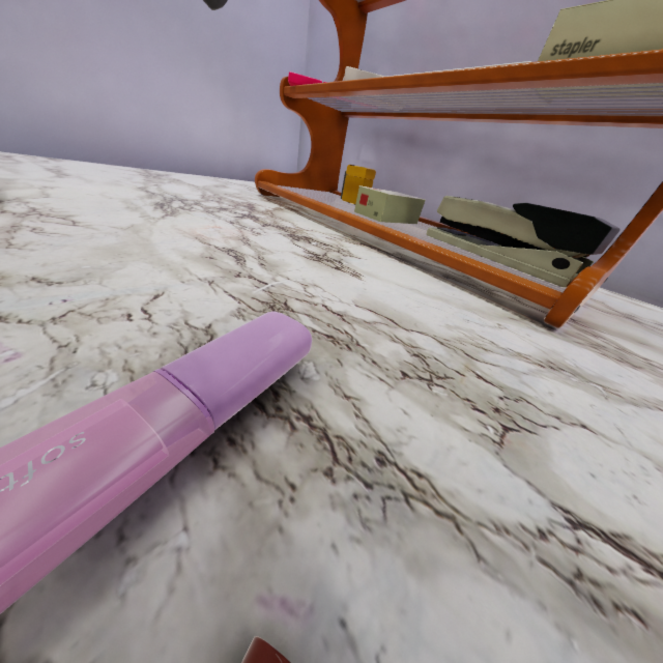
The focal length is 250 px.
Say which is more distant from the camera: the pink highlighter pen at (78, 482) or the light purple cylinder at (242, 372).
The light purple cylinder is further.
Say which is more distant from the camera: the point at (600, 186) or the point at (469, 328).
The point at (600, 186) is further.
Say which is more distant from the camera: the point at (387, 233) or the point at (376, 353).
The point at (387, 233) is further.
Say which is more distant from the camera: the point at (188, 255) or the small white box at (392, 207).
The small white box at (392, 207) is further.
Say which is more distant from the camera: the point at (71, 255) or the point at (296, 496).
The point at (71, 255) is further.
